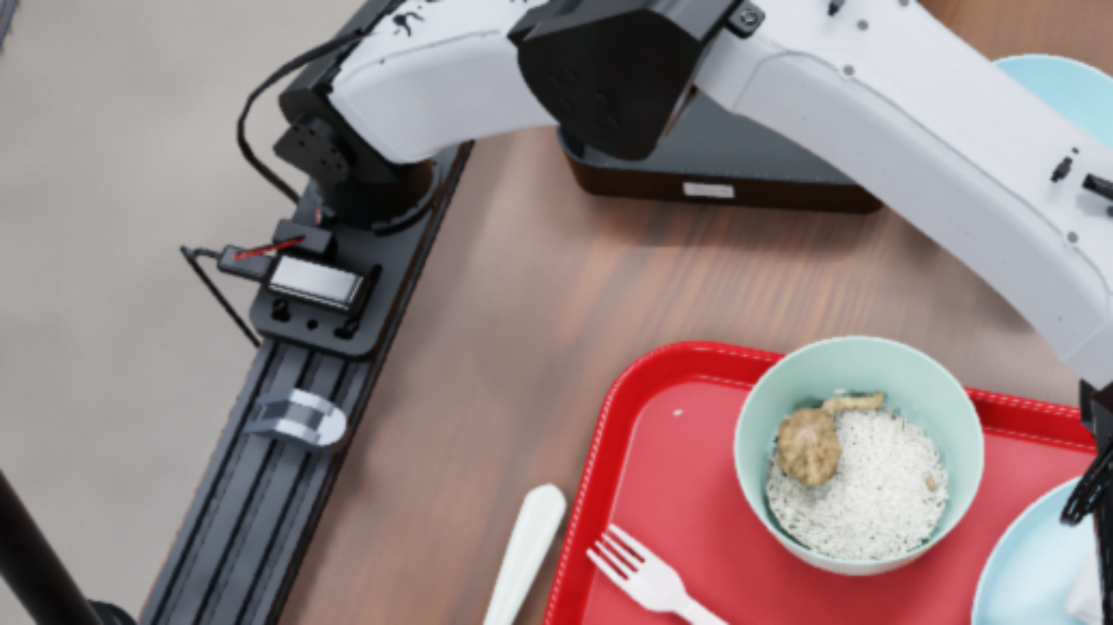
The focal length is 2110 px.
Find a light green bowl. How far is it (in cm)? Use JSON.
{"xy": [806, 383], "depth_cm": 105.6}
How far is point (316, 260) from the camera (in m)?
1.088
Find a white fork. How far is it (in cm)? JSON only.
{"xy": [649, 578], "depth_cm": 103.7}
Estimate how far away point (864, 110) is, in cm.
70.8
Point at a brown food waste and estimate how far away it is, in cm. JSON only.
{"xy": [802, 441], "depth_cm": 102.9}
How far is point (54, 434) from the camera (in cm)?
196.2
